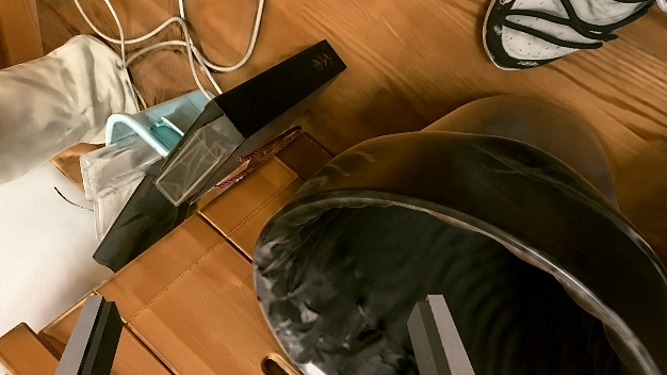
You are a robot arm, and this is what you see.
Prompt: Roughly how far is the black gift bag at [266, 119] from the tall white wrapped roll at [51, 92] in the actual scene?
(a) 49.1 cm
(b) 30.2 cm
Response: a

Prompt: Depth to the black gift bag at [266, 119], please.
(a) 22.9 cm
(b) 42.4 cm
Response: b

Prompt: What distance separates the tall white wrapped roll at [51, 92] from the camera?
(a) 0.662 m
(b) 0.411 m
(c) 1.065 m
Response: a

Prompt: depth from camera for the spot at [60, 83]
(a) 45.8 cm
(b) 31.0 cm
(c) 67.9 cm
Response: c

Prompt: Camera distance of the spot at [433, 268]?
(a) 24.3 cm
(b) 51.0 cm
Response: b

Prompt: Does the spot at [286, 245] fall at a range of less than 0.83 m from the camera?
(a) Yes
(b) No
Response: a

